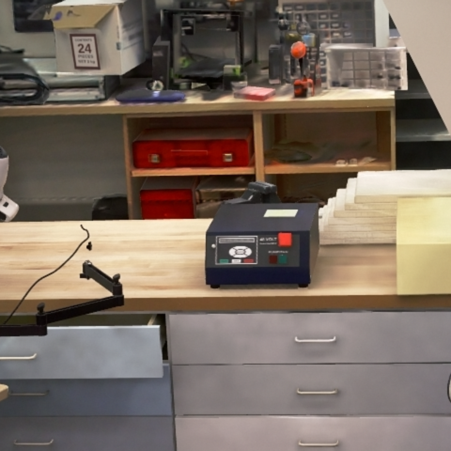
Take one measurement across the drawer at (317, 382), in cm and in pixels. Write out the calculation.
Actual span ≈ 14.1 cm
Edges: (317, 363), (317, 414)
Apparent span = 414 - 363 = 51 px
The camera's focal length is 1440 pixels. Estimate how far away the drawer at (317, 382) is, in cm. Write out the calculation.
Distance from the camera = focal length × actual span / apparent span = 1440 × 14.1 / 51 = 398.1 cm
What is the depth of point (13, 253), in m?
4.26
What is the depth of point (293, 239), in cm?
379.8
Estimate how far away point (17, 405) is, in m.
3.89
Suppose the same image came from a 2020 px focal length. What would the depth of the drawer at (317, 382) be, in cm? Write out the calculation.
Distance from the camera = focal length × actual span / apparent span = 2020 × 14.1 / 51 = 558.5 cm
